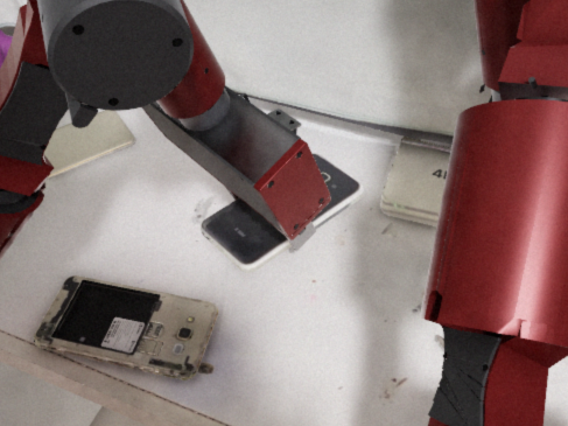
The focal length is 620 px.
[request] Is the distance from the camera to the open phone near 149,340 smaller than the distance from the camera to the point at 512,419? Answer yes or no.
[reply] no
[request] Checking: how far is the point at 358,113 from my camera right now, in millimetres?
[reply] approx. 645mm
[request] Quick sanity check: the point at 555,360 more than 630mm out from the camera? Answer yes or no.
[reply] no
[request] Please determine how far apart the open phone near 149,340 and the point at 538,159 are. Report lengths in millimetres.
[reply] approx. 370mm
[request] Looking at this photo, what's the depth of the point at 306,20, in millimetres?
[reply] approx. 592mm
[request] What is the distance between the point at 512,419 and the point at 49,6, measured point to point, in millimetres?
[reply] approx. 247mm
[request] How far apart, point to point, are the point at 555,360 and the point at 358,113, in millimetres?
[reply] approx. 423mm
